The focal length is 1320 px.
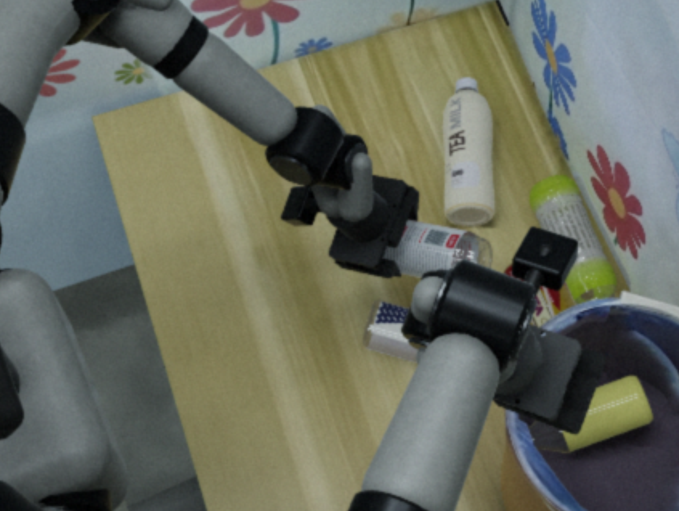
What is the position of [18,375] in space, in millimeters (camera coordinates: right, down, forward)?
(-249, 93, 1028)

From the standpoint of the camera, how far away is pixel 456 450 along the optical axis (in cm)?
83.9

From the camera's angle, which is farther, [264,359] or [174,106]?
[174,106]

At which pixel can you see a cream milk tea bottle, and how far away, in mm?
[466, 134], 1741 mm

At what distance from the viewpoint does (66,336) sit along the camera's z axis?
1.06 metres

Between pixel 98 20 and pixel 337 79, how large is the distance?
0.70 m

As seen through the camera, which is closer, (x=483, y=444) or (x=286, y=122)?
(x=286, y=122)

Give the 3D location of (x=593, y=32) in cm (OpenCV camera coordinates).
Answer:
(29.0, -25.4, 150.2)

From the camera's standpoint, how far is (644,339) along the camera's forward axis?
4.785ft

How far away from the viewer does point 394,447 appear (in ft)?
2.75

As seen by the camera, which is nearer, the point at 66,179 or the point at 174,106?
the point at 174,106

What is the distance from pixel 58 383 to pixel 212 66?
369 mm

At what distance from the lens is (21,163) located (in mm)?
1903

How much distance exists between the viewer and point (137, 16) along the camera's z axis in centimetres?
121.7

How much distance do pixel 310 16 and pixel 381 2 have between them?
0.336 feet

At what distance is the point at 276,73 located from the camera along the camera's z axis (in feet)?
6.11

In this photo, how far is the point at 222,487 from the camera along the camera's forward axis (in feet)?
5.28

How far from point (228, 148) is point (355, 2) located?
265 millimetres
